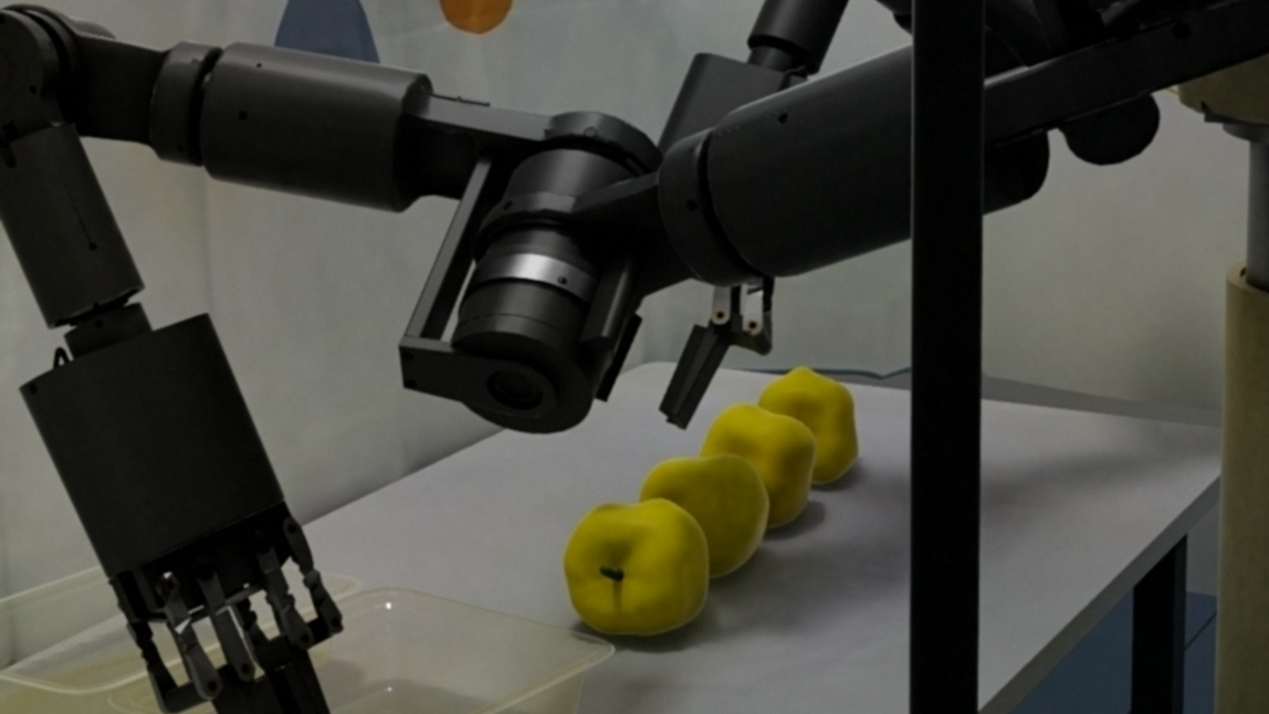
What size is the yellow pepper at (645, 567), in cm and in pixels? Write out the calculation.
Actual size ≈ 8.2 cm
Edge pixels: (565, 574), (708, 562)
Size in pixels = √((708 − 565)² + (574 − 562)²) = 144 px
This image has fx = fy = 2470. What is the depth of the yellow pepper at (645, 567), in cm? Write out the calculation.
Depth = focal length × actual size ÷ size in pixels = 2470 × 8.2 ÷ 144 = 140.7 cm
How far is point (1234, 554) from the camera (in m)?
1.285
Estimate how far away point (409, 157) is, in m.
1.121
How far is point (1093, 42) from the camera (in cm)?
93.3
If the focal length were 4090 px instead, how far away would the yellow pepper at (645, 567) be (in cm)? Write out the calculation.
Depth = focal length × actual size ÷ size in pixels = 4090 × 8.2 ÷ 144 = 232.9 cm
